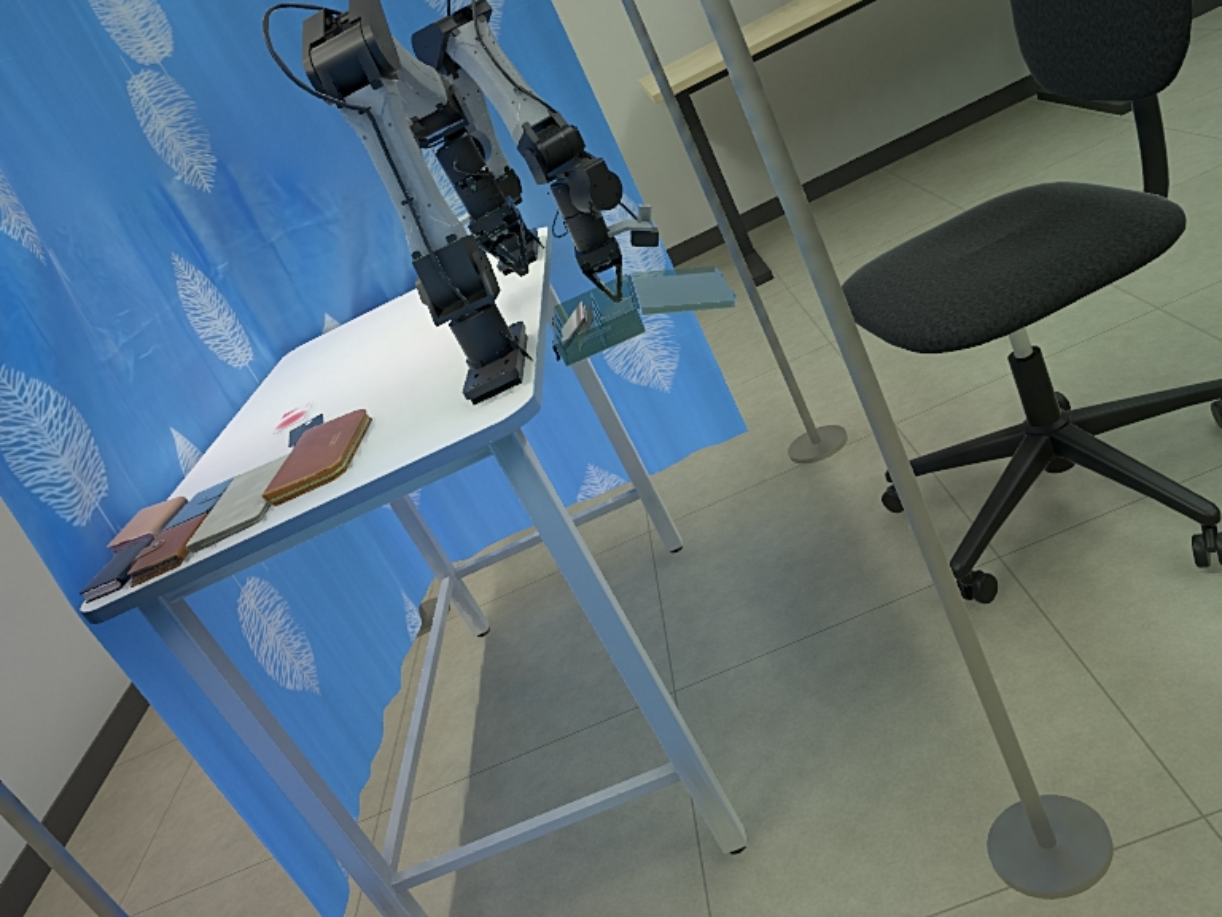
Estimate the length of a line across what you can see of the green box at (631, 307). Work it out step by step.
Physical size ≈ 28.3 cm
Edge pixels: (554, 335), (722, 275)
Size in the image = sqrt((722 - 554)^2 + (335 - 275)^2) = 178 px
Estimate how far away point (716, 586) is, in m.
2.020
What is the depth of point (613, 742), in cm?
174.9
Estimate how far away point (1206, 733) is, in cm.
125.0
